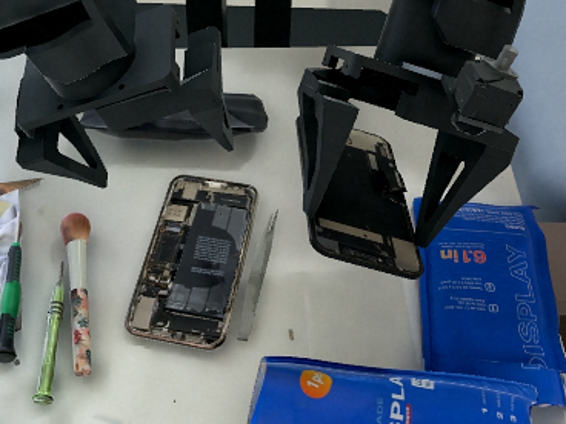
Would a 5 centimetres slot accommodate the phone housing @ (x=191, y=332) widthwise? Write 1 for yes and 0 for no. 0
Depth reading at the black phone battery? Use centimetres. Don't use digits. Sixty-five centimetres.
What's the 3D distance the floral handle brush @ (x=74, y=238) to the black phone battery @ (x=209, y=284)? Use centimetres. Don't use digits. Eleven centimetres.
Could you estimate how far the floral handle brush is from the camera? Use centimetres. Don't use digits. Sixty-seven centimetres.
